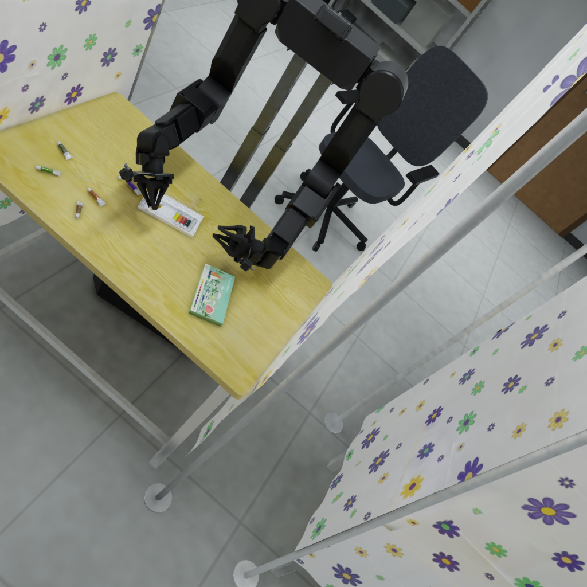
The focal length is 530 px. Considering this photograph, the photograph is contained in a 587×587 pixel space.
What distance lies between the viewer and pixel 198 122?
1.545m

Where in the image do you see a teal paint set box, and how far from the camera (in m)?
(210, 309), 1.475 m

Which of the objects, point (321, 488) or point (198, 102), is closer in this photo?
point (198, 102)

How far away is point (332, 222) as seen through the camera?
330.6 centimetres

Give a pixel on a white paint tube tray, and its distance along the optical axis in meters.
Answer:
(172, 208), 1.635 meters

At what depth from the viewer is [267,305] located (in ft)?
5.303

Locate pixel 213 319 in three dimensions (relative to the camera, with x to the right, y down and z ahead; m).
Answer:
(-0.222, 0.071, 1.463)

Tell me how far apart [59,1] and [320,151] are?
67.77 inches

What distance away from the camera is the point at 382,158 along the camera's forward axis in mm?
3067

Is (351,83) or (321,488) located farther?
(321,488)

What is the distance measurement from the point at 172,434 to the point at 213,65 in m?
1.322

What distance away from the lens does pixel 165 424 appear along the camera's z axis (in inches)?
79.98

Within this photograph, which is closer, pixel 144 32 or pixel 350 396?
pixel 144 32

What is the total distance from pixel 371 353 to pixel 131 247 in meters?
1.667

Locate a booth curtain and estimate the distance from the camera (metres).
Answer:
(516, 112), 0.964 metres

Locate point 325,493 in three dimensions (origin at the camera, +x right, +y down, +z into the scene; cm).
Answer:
(13.4, 84.1, 221.2)

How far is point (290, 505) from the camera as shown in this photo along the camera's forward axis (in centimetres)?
210.5

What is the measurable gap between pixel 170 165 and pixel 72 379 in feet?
2.864

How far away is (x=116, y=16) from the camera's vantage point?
5.035 ft

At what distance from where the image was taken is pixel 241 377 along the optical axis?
1.422 m
